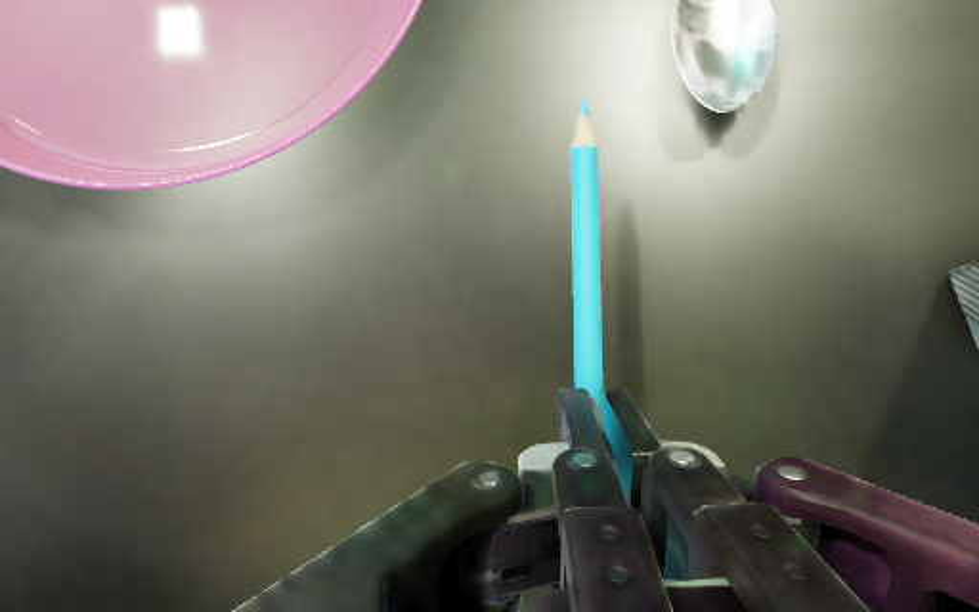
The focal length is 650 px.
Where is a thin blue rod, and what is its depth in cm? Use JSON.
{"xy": [586, 264], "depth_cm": 16.9}
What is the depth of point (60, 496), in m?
0.20
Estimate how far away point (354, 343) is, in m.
0.21
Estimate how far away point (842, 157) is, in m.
0.22
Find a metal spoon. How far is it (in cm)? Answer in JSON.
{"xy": [706, 44], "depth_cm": 21.4}
